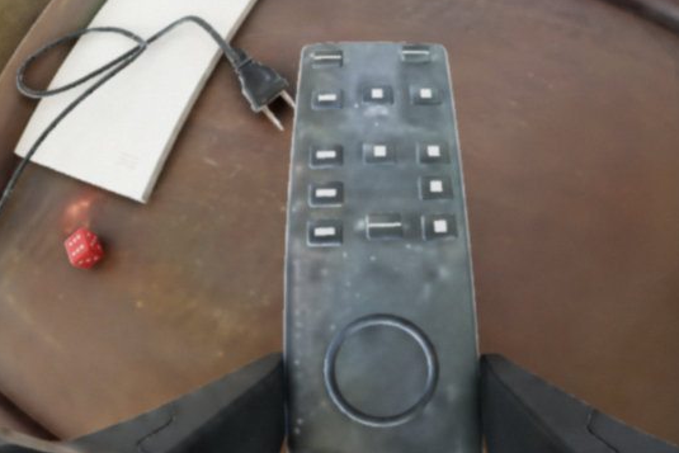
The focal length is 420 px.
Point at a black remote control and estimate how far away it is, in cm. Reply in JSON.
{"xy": [372, 442], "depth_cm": 8.0}
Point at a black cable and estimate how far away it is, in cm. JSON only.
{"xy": [253, 76], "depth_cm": 18.6}
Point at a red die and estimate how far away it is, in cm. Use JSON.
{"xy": [81, 240], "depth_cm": 16.2}
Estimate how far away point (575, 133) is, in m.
0.204
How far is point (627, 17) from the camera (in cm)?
23.4
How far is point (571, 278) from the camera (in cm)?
18.3
